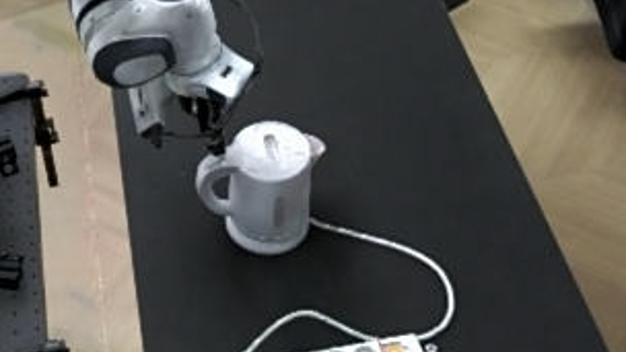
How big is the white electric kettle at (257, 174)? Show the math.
True size ≈ 19.0 cm
Edge pixels: (243, 234), (270, 121)
Apparent size = √((270 - 243)² + (234 - 121)²) = 116 px
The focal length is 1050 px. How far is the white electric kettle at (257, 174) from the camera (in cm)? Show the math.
Depth = focal length · true size / apparent size = 1050 · 19.0 / 116 = 172.0 cm
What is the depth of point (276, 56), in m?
2.04
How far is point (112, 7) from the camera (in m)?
1.39
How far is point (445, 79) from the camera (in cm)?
198.7
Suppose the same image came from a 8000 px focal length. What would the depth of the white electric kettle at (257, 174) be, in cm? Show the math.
Depth = focal length · true size / apparent size = 8000 · 19.0 / 116 = 1310.3 cm
